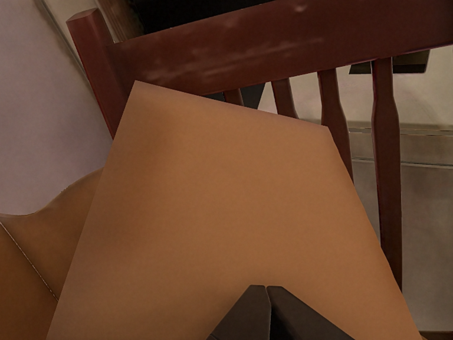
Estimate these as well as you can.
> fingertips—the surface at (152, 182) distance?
Around 2.2 in.
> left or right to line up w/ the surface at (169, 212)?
Left.
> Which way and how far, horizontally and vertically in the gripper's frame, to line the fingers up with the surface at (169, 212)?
Left 1.1 in / up 0.7 in.
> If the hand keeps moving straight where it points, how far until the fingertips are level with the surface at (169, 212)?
Around 1.0 in.
